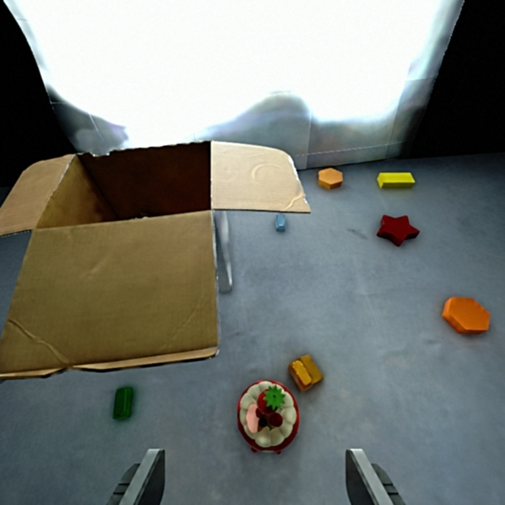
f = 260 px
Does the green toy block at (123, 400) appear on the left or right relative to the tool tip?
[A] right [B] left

B

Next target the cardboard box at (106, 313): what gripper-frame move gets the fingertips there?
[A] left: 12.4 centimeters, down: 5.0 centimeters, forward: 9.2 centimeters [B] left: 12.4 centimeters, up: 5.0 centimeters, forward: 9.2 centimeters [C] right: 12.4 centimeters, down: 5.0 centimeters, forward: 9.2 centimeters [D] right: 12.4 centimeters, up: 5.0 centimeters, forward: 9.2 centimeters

B

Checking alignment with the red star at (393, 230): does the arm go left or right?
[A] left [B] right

B

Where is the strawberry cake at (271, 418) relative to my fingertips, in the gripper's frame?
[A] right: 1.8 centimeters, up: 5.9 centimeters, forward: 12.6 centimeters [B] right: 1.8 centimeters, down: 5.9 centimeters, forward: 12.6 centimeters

B

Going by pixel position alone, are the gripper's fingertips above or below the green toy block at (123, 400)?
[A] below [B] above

A

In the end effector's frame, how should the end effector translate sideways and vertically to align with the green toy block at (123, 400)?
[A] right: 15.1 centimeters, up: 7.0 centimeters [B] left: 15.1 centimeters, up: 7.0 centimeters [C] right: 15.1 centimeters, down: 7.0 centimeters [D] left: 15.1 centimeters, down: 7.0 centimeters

D

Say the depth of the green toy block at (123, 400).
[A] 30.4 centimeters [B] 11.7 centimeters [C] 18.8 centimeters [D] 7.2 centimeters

A

